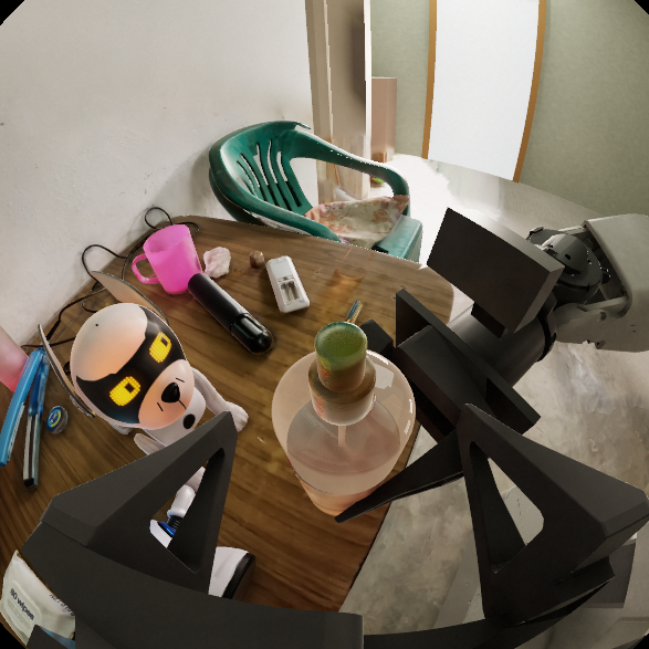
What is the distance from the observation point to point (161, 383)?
185mm

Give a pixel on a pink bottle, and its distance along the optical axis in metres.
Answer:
(348, 456), 0.081 metres

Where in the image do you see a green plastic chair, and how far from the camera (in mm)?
(284, 201), 963 mm

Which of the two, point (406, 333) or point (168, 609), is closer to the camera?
point (168, 609)

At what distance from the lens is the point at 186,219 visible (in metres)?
0.680

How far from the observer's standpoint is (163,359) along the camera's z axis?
18.8 cm

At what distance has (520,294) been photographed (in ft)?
0.264

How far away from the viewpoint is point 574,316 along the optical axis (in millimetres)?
155

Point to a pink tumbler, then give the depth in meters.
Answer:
[4, 351], 0.299 meters

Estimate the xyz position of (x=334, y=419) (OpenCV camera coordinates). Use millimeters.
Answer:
(3, 27, 83)

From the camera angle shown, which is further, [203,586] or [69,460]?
[69,460]

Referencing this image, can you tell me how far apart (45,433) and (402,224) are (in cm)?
102.0

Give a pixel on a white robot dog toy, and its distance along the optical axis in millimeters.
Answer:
(144, 365), 174 millimeters

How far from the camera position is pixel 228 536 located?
24.2cm

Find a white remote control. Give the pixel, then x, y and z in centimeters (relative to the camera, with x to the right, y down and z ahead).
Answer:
(288,292), at (-5.6, -4.9, 46.2)

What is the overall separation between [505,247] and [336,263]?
1.441 ft

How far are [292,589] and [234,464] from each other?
5.70 inches

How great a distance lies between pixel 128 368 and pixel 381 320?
1.077 feet

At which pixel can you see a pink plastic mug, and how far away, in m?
(171, 262), 0.433 m

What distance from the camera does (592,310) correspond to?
0.150 meters

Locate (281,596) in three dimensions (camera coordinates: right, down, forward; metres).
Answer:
(-0.041, 0.250, 0.202)

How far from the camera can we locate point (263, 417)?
33.3 cm

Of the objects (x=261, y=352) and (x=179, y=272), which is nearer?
(x=261, y=352)
